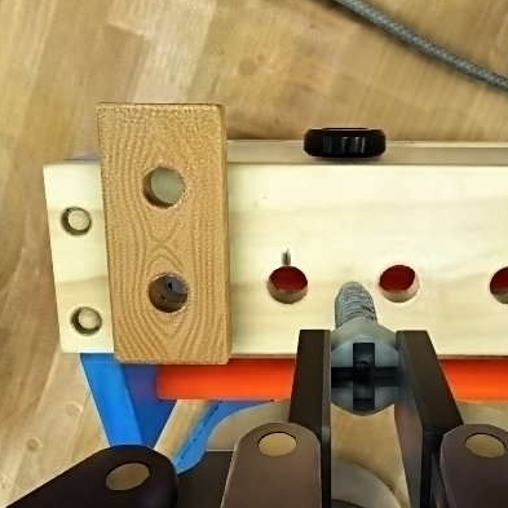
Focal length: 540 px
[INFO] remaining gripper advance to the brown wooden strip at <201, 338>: 2.6 in
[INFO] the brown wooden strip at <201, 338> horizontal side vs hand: left
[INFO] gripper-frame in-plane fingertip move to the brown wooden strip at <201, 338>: left by 2.1 in; down by 0.9 in
